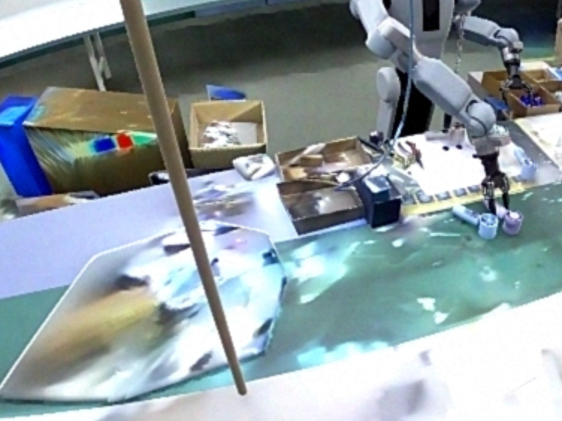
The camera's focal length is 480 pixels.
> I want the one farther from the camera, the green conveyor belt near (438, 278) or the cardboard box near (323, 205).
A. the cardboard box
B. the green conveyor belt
A. the cardboard box
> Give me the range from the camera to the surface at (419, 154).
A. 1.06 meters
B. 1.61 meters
B. 1.61 meters
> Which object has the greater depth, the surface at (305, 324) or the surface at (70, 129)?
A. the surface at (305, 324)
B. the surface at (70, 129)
B. the surface at (70, 129)
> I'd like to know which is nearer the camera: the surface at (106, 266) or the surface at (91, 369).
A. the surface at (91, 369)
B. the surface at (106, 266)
A. the surface at (91, 369)
